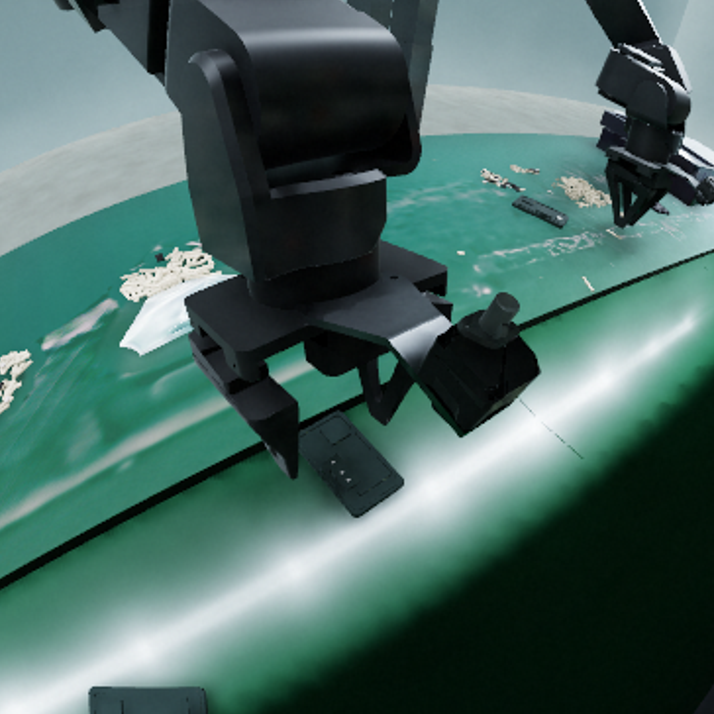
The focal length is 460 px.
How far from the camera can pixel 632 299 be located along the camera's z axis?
0.450m

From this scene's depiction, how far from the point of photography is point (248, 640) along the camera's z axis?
0.200m

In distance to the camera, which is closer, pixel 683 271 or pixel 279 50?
pixel 279 50

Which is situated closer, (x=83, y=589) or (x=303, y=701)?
(x=303, y=701)

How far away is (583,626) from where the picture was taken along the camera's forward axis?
211 mm

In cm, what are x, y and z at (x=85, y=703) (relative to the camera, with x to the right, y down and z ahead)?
(-15.2, 17.4, 16.3)

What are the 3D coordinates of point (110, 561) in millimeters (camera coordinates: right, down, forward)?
(-148, 113, 222)

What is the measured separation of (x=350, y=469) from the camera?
0.267 metres

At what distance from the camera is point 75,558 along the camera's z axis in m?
0.221

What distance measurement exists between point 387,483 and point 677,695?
0.238 metres

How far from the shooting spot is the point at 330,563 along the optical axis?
23.4 cm

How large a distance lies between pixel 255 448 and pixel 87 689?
0.588 feet

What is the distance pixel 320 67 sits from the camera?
0.125 m

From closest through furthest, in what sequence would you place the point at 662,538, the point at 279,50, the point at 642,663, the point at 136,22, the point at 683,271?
the point at 279,50 < the point at 136,22 < the point at 642,663 < the point at 662,538 < the point at 683,271

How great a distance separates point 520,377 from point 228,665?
200mm

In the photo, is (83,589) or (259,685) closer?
(259,685)

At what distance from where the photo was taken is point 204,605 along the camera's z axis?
211 mm

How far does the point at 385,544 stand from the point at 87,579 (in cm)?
18.1

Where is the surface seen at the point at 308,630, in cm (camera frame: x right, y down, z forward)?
(-2.6, 14.1, 20.7)

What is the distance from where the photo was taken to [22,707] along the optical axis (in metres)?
0.152

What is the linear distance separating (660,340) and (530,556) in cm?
30.3

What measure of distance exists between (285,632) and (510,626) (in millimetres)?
126

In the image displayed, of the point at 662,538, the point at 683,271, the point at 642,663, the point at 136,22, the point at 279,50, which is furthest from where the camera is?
the point at 683,271
